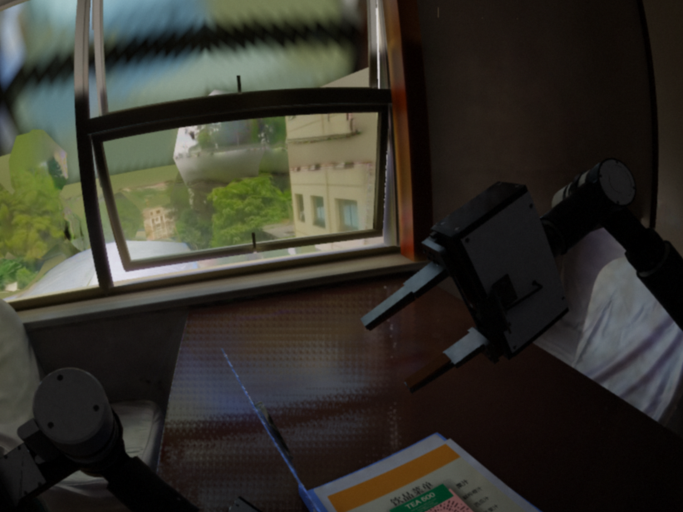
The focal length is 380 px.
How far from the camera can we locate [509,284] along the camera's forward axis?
11.97 inches

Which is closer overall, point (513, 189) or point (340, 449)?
point (513, 189)

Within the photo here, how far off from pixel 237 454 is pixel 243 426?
0.234 feet

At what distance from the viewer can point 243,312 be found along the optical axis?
1.119 m

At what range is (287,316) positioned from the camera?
107.4 centimetres

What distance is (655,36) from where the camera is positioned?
2.638ft

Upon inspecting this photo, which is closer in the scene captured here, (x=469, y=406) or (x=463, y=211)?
(x=463, y=211)

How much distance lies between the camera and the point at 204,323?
1.052 metres

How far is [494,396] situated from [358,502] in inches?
13.15

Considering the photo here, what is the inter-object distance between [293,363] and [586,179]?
2.198 ft

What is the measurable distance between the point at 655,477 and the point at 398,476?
1.293ft

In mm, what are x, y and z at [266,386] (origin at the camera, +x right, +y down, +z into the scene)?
(-151, 261, 720)

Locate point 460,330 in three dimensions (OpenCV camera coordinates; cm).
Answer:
(29.7, 18.3, 90.3)

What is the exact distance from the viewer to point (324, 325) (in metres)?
0.997

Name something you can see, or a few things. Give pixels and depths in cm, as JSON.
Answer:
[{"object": "menu folder", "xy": [370, 489], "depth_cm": 44.2}]

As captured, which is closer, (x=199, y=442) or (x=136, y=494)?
(x=136, y=494)

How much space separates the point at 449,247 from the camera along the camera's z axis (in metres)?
0.306

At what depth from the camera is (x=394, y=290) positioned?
1.224m
